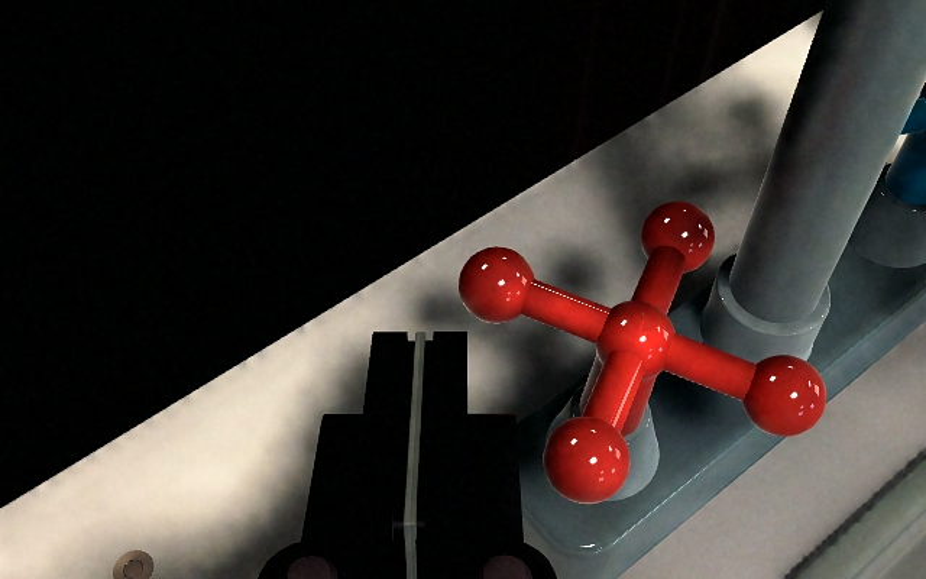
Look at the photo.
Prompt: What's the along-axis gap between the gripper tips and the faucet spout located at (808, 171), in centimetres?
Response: Approximately 2.2 centimetres

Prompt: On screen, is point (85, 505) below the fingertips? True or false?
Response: True

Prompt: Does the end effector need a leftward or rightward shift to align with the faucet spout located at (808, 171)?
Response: Right

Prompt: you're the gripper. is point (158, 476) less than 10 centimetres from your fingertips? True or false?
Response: True

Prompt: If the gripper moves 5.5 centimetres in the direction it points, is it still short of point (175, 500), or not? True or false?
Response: False

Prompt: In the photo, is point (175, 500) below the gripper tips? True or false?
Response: True

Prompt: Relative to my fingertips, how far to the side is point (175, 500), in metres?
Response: 0.053 metres left

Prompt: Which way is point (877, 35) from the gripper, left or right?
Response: Right

